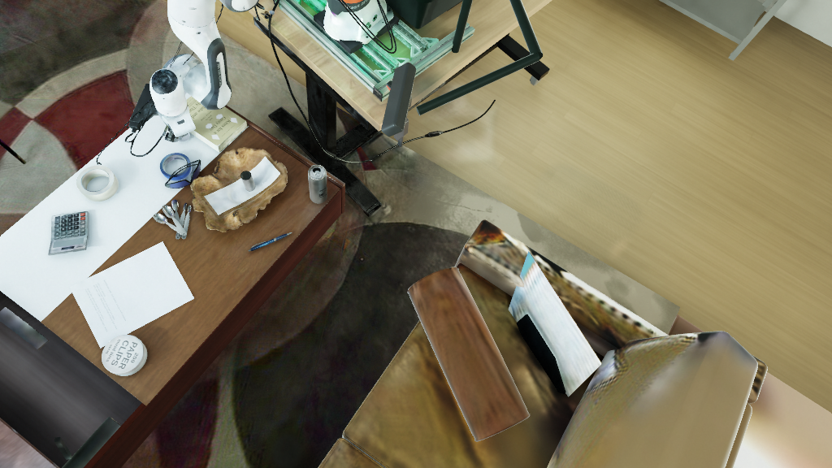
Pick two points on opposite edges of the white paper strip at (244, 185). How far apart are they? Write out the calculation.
Real span ≈ 23.4 cm
Opposite edges: (212, 207), (274, 166)
Span in the image = √((274 − 212)² + (207 − 166)²) = 74 px
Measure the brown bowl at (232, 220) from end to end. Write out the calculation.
Real span ≈ 29.0 cm
Opposite edges: (204, 216), (271, 157)
Span in the image = √((271 − 204)² + (216 − 157)²) = 89 px
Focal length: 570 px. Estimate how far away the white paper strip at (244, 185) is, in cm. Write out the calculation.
Depth = focal length × real span / span in the image = 570 × 23.4 / 74 = 180.2 cm
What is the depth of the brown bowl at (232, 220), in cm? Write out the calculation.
Depth = focal length × real span / span in the image = 570 × 29.0 / 89 = 185.7 cm
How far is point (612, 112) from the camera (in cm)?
273.7
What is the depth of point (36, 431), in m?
1.643
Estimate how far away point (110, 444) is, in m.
1.492
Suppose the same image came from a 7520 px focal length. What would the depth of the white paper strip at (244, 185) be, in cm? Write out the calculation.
Depth = focal length × real span / span in the image = 7520 × 23.4 / 74 = 2377.9 cm
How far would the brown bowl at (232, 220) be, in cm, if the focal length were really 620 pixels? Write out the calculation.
Depth = focal length × real span / span in the image = 620 × 29.0 / 89 = 202.0 cm
